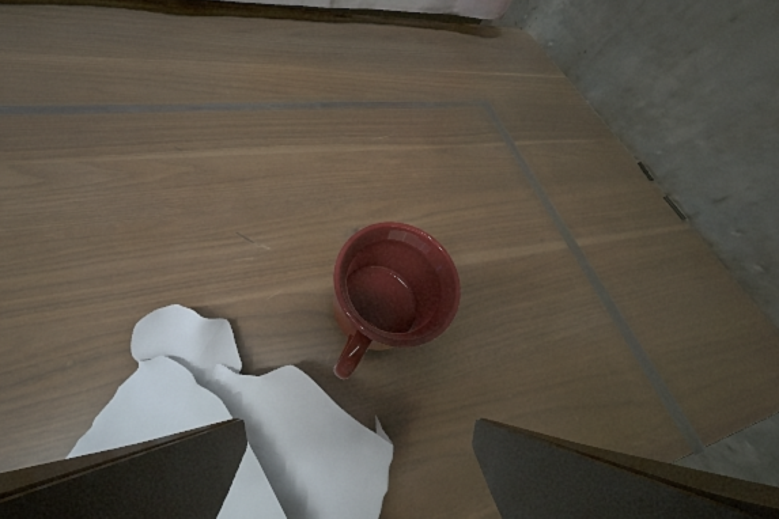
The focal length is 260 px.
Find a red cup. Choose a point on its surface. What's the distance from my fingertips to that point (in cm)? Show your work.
Where the fingertips would meet: pixel (359, 430), depth ~ 8.5 cm
Red cup: pixel (396, 295), depth ~ 25.8 cm
Forward = object depth - fingertip depth = 25.8 - 8.5 = 17.3 cm
Right of the fingertips ~ 3.5 cm
Down from the fingertips ~ -1.2 cm
Distance = sqrt(forward**2 + right**2 + down**2) = sqrt(17.3**2 + 3.5**2 + (-1.2)**2) = 17.7 cm
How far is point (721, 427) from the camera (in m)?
0.26
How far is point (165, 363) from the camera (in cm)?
18.1
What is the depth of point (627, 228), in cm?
35.8
